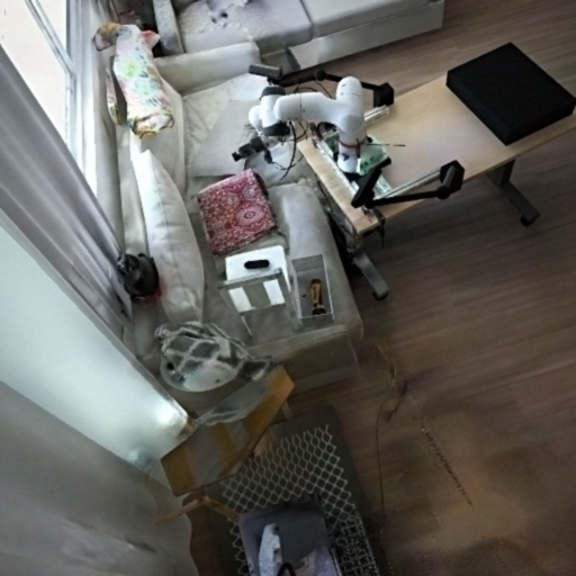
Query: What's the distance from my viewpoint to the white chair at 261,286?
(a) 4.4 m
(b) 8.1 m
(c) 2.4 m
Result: c
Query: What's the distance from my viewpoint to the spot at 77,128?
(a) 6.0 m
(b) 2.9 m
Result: b
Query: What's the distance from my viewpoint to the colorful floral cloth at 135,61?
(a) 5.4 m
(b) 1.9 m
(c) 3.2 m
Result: c
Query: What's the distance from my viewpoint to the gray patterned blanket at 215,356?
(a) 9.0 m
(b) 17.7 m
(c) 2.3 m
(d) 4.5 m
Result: c
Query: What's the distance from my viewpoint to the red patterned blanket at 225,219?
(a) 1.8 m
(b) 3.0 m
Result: b
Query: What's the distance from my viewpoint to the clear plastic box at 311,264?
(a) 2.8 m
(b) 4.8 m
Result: a
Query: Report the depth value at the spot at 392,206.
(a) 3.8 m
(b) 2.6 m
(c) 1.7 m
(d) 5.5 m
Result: b
